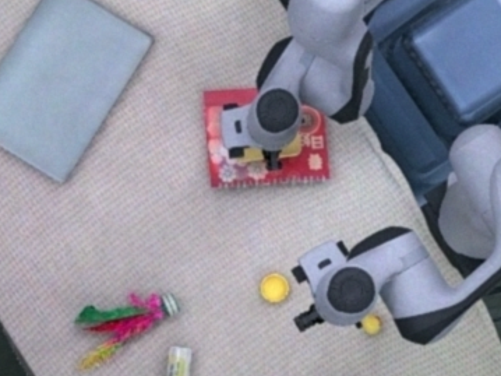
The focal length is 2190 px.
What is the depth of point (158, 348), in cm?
382.5
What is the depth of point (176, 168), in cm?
386.5
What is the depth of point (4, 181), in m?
3.855
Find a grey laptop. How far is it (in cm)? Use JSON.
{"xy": [102, 58], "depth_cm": 387.0}
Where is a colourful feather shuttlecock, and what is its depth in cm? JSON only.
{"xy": [113, 345], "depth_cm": 381.4}
